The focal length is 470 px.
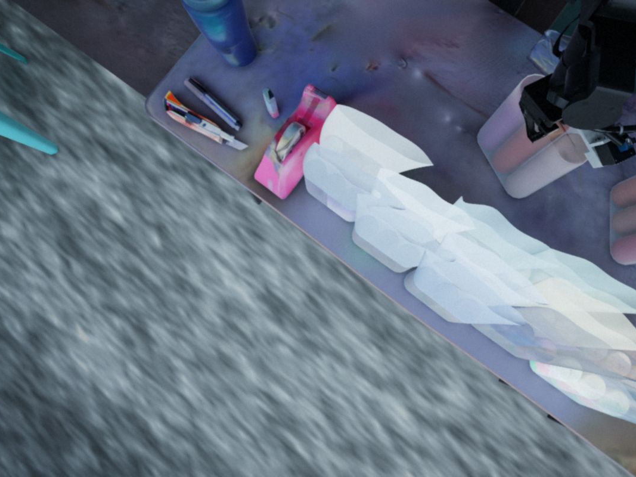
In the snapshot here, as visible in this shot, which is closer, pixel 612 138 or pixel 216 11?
pixel 612 138

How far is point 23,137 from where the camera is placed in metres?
1.514

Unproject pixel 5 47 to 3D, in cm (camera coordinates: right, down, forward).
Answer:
(-109.5, -66.9, 162.2)

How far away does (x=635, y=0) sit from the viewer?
456 millimetres

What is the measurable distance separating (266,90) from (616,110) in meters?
0.529

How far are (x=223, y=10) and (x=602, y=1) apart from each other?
51.3 cm

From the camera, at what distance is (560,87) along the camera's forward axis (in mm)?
554

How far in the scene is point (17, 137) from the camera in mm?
1501

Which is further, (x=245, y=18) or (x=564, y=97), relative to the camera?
(x=245, y=18)

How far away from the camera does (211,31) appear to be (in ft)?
2.522

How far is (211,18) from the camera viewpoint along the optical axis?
732 mm

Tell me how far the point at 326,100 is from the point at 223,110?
20.9 cm

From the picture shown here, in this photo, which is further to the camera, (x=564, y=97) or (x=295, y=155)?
(x=295, y=155)

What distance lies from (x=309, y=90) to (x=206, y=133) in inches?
8.46

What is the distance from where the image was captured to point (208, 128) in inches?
34.53

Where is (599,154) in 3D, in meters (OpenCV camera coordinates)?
(0.356, -0.107, 0.604)

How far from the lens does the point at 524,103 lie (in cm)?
64.8
